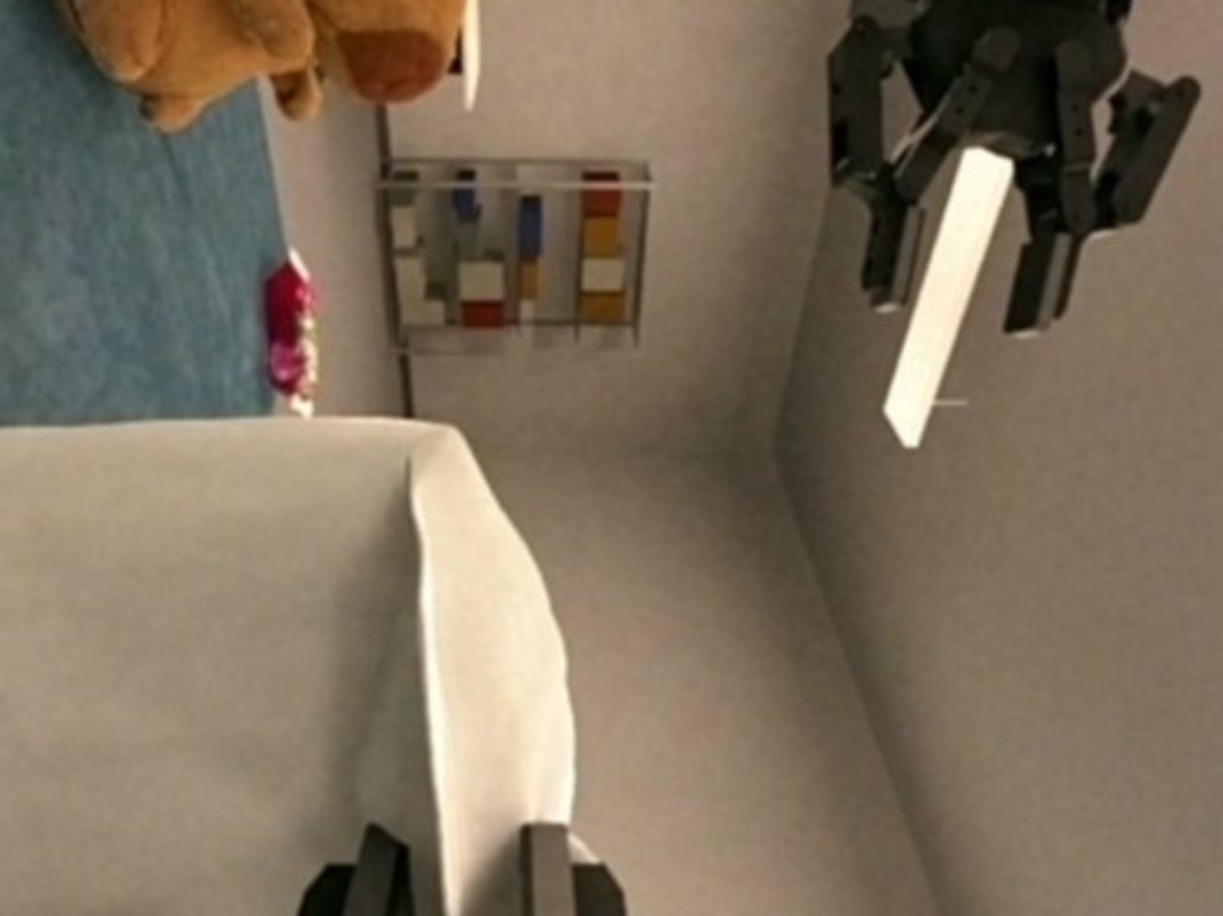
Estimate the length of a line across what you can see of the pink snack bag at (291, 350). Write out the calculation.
True span ~ 14.7 cm
Edge pixels: (288, 260), (293, 405)
Span in the image = sqrt((293 - 288)**2 + (405 - 260)**2) = 145 px
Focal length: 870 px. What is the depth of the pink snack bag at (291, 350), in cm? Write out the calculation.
Depth = focal length * true span / span in the image = 870 * 14.7 / 145 = 88.2 cm
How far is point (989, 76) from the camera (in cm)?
32.2
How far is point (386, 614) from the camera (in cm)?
11.5
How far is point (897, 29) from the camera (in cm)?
33.4
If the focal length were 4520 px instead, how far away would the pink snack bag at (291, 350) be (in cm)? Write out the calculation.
Depth = focal length * true span / span in the image = 4520 * 14.7 / 145 = 458.2 cm
